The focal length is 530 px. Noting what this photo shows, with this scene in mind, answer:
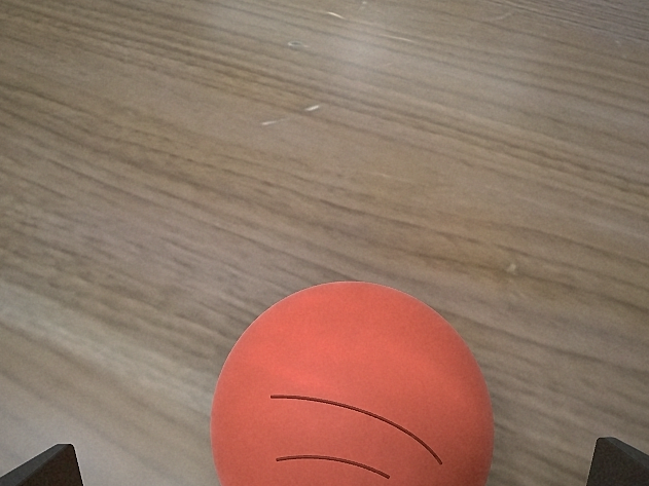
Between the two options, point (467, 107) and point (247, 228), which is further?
point (467, 107)

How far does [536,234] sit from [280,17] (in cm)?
13.9

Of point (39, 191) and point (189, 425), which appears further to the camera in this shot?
point (39, 191)

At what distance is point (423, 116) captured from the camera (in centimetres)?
20.2

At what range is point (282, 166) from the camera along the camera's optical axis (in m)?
0.191

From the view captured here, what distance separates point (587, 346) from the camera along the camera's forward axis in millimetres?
160

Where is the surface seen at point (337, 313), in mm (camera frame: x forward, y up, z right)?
(103, -14, 3)

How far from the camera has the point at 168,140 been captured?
0.647 feet

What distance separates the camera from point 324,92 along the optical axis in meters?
0.208

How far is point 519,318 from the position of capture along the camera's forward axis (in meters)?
0.164

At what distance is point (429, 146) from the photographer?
19.6cm

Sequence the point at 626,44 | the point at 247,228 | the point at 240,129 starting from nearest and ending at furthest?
the point at 247,228, the point at 240,129, the point at 626,44

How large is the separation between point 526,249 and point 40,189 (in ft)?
0.549

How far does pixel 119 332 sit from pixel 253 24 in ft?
0.461

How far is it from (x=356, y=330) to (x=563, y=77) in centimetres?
16.5

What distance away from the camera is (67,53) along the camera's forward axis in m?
0.218

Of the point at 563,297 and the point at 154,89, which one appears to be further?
the point at 154,89

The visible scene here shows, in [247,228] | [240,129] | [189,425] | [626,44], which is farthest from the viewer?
[626,44]

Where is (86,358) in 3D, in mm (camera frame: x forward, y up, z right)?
(158, -34, -71)

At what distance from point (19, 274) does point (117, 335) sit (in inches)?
1.61

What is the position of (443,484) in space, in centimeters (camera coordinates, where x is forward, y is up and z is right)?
(9.3, -4.2, 2.1)

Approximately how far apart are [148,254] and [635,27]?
217 millimetres

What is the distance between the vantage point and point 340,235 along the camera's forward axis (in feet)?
0.584
